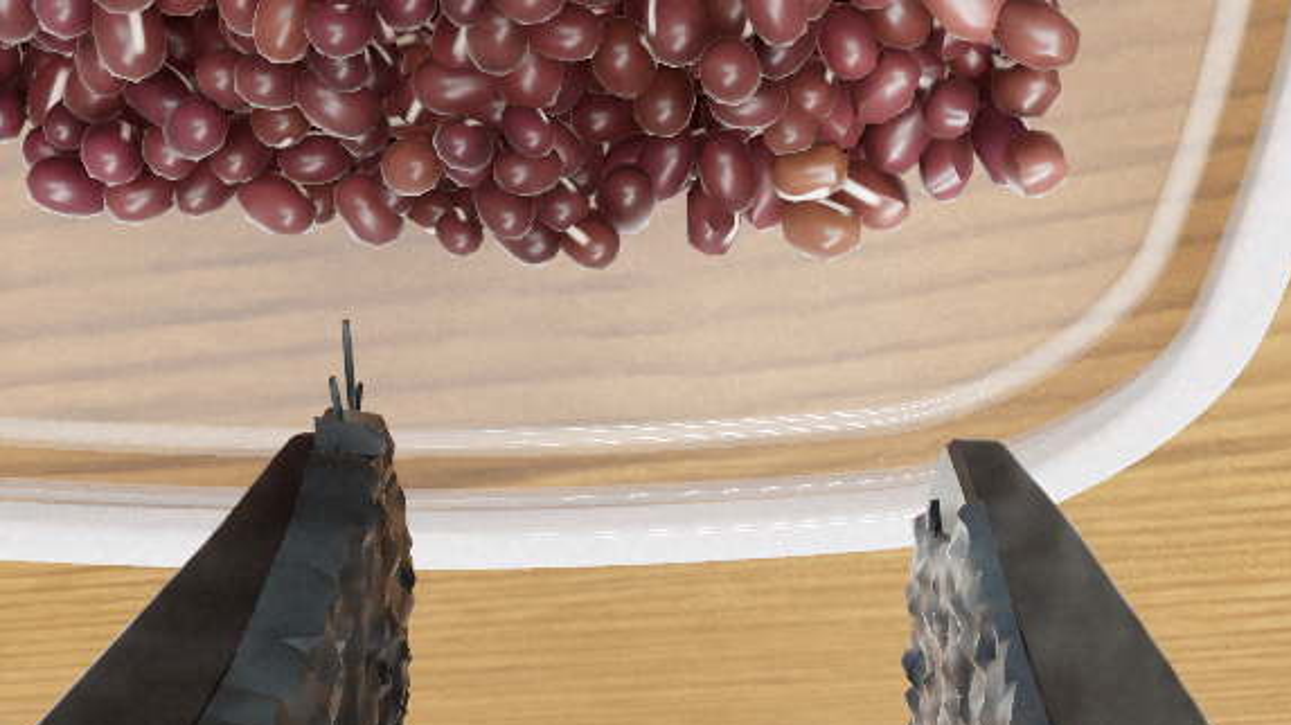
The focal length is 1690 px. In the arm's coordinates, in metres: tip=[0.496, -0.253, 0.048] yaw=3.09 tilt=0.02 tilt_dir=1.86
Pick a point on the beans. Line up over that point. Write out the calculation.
Beans: at (589, 239)
Spot straight below the gripper: above the picture
Error right in the picture ≈ -0.009 m
Error up in the picture ≈ -0.031 m
Picture right, in the arm's axes = (cos(yaw), sin(yaw)) = (cos(3.09), sin(3.09)) = (-0.999, 0.052)
Picture up, in the arm's axes = (-sin(yaw), cos(yaw)) = (-0.052, -0.999)
Move = error right × picture right + error up × picture up = -0.009 × (-0.999, 0.052) + (-0.031) × (-0.052, -0.999) = (0.011, 0.031) m
New position = tip + move = (0.496, -0.253) + (0.011, 0.031) = (0.507, -0.222) m
Length of the move = √(0.011² + 0.031²) = 0.033 m
Already lined up (within 0.02 m)? 0.033 ≥ 0.02, so no
